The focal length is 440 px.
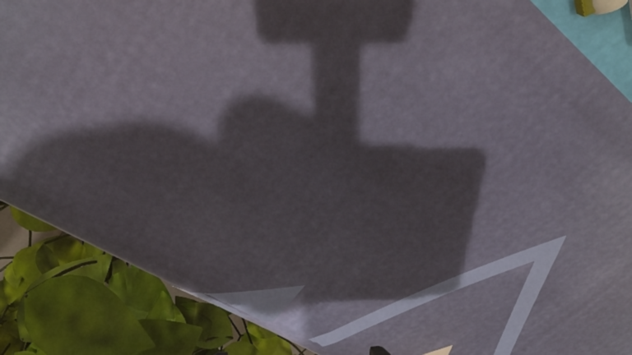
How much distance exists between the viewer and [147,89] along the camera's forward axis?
13.7 centimetres

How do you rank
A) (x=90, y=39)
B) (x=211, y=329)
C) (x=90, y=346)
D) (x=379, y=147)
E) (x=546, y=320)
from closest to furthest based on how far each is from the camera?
(x=90, y=39) < (x=379, y=147) < (x=546, y=320) < (x=90, y=346) < (x=211, y=329)

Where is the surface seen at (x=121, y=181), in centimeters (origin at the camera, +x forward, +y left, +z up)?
(15.3, 6.7, -0.1)

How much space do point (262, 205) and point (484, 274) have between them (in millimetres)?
98

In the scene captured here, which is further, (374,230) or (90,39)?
(374,230)

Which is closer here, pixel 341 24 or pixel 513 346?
pixel 341 24

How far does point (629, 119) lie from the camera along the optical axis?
0.15 meters

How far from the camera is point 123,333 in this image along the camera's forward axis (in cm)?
22.9

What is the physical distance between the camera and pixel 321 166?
15.4 cm

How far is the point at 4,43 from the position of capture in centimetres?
12.8

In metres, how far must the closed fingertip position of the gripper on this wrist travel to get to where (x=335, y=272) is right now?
0.07

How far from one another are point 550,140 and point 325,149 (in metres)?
0.08

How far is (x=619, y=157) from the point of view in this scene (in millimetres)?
159

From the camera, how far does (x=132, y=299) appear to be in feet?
1.03

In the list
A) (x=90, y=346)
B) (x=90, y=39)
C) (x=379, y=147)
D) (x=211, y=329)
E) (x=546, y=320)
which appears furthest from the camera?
(x=211, y=329)

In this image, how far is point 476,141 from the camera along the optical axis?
15.2 centimetres

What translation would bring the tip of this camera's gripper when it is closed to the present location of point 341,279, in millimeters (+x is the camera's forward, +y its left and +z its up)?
(72, -15, 6)

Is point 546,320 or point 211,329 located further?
point 211,329

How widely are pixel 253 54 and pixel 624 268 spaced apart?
176 millimetres

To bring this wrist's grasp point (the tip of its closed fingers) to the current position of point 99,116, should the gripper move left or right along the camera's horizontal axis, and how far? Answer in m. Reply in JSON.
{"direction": "left", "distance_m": 0.064}

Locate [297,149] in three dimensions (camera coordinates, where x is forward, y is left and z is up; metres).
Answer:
(0.150, 0.006, 0.009)

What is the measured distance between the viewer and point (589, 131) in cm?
15.2

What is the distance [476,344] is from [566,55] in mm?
137

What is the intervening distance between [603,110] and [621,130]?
0.46 inches

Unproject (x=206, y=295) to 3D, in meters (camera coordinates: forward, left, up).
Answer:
(0.184, 0.046, -0.049)

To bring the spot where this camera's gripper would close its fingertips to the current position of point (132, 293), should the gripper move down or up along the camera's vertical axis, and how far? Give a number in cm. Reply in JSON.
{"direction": "down", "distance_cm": 3.5}

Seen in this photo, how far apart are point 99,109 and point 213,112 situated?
36mm
